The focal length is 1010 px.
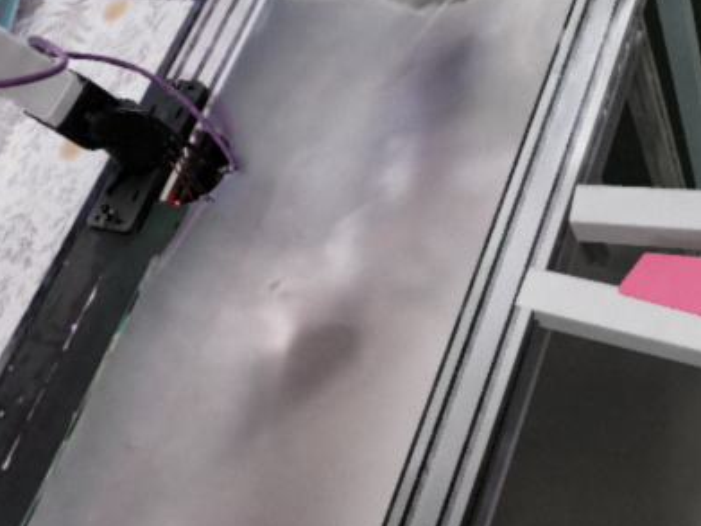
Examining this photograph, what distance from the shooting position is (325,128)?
1.062m

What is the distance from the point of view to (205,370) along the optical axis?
97.3 cm

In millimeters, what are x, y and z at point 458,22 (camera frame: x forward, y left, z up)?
(1060, -113, 254)

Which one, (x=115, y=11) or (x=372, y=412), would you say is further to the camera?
(x=115, y=11)

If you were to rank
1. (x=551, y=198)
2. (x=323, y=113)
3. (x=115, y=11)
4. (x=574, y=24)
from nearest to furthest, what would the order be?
1. (x=551, y=198)
2. (x=574, y=24)
3. (x=323, y=113)
4. (x=115, y=11)

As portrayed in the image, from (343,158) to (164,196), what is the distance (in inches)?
8.44

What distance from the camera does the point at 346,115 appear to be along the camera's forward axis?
1059 millimetres

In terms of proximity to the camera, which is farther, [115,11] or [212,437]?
[115,11]

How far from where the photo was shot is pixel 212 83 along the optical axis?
1.174 meters

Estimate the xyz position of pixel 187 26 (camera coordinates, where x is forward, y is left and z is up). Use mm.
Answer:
(1243, 203, 294)

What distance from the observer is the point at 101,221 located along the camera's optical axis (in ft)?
3.618

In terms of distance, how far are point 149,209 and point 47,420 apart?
0.248m

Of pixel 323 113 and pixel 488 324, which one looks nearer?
pixel 488 324

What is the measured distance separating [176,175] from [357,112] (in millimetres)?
218

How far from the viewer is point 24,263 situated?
1137 mm

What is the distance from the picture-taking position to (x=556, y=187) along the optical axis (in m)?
0.930

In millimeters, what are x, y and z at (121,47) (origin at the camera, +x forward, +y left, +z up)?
(1259, 289, 271)

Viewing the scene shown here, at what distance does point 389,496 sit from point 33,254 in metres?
0.532

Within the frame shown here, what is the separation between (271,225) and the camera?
102.7cm

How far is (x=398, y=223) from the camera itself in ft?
3.169

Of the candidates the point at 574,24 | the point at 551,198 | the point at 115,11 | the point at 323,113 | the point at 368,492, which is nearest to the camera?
the point at 368,492

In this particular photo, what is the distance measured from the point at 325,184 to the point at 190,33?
0.330 metres

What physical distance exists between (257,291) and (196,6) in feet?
1.459
